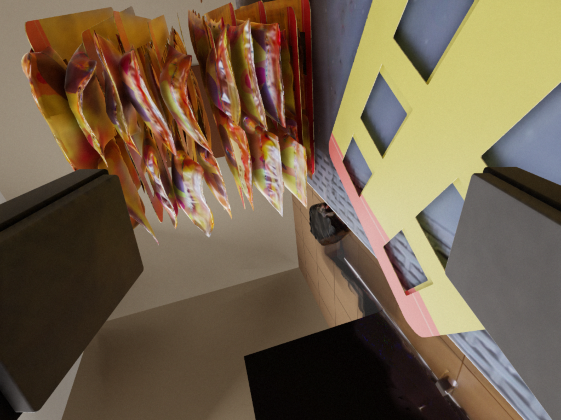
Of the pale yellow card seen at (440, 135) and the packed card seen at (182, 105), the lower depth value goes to the pale yellow card.
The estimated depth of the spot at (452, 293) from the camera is 148 millimetres.
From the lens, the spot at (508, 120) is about 101 millimetres away.
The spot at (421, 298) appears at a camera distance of 175 millimetres.
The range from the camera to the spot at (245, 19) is 280 millimetres.
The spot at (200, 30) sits 248 millimetres from the camera.
